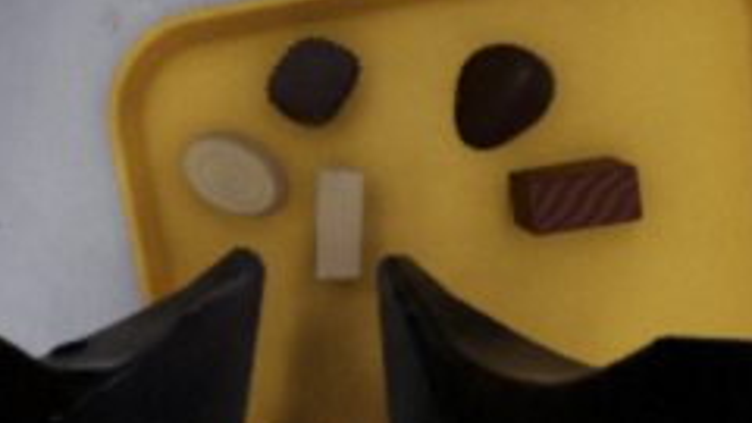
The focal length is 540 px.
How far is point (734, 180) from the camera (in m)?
0.182
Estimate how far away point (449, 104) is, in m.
0.183
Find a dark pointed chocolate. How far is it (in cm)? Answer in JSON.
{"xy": [493, 117], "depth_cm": 17.4}
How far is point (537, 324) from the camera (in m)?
0.191
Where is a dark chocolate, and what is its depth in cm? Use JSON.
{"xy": [299, 83], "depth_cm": 17.2}
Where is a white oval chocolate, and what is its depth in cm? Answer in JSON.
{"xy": [261, 189], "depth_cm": 17.7}
